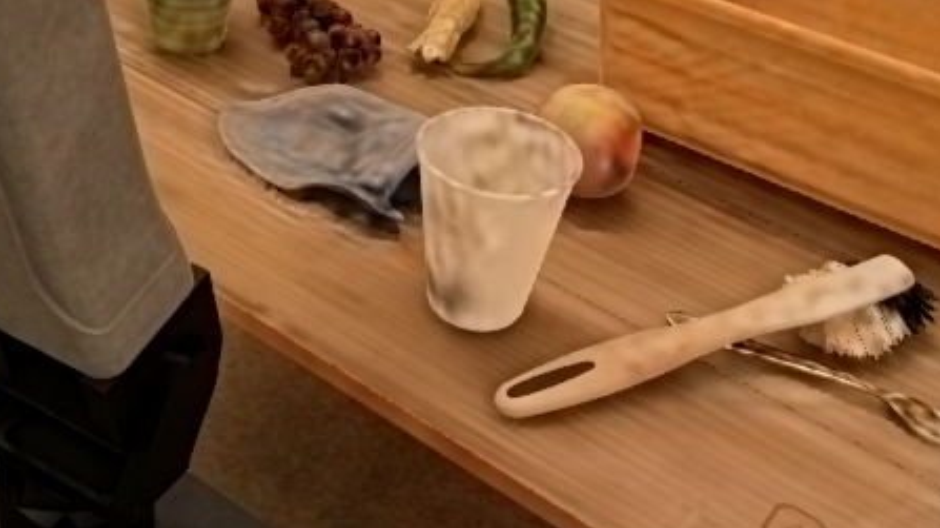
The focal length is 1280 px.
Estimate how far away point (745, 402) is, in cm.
66.8
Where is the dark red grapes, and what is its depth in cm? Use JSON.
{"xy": [303, 7], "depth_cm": 93.7}
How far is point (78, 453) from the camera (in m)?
0.502
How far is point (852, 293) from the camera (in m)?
0.705
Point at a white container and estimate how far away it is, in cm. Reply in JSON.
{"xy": [503, 186], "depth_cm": 71.6}
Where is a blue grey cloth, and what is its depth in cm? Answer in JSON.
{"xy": [287, 137], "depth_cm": 83.4}
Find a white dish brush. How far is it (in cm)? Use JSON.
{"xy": [869, 314], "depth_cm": 70.2}
